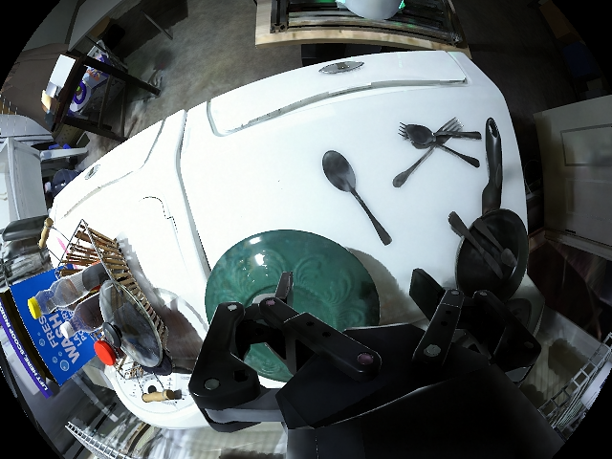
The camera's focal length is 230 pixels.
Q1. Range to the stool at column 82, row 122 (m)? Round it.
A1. Around 0.73 meters

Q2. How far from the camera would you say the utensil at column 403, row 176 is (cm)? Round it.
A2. Around 35 centimeters

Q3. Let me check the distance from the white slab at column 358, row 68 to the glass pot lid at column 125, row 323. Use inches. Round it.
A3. Around 25 inches

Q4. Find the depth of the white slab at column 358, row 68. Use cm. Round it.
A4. Around 37 centimeters

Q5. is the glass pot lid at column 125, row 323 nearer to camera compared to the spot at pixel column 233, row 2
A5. Yep

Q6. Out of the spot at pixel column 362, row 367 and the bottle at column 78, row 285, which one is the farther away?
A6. The bottle at column 78, row 285

